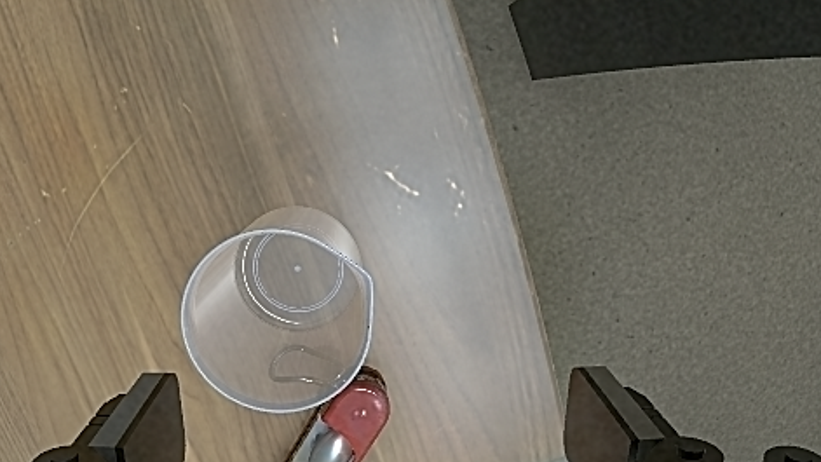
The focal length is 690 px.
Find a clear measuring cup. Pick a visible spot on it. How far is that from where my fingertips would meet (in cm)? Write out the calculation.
Where the fingertips would meet: at (374, 400), depth ~ 15.4 cm
Clear measuring cup: at (274, 290), depth ~ 36.6 cm
Ahead = object depth - fingertip depth = 36.6 - 15.4 = 21.2 cm
Right of the fingertips ~ -4.5 cm
Down from the fingertips ~ -3.0 cm
Distance = sqrt(ahead**2 + right**2 + down**2) = sqrt(21.2**2 + (-4.5)**2 + (-3.0)**2) = 21.9 cm
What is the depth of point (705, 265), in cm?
123.7
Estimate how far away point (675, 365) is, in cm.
129.8
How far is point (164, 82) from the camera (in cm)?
33.8
